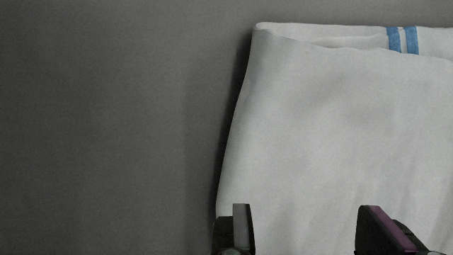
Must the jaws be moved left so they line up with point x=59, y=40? yep
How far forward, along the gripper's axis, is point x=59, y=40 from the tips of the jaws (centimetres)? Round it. about 4 cm
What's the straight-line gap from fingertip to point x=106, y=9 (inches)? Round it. about 5 in
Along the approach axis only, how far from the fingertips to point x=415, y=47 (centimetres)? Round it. about 10 cm
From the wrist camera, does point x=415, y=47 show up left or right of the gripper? right
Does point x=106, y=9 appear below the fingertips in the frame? nope
